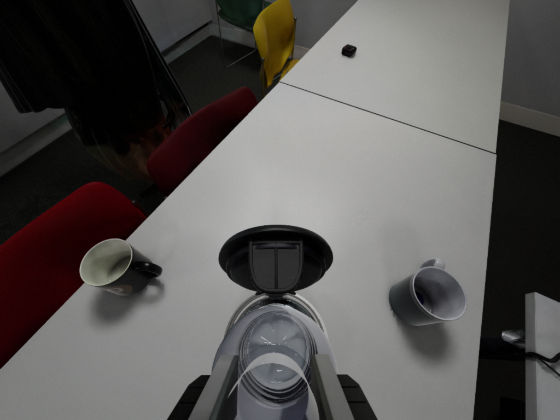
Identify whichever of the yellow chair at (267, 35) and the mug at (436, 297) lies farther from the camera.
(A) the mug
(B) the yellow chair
B
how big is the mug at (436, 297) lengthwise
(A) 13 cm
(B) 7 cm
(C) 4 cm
A
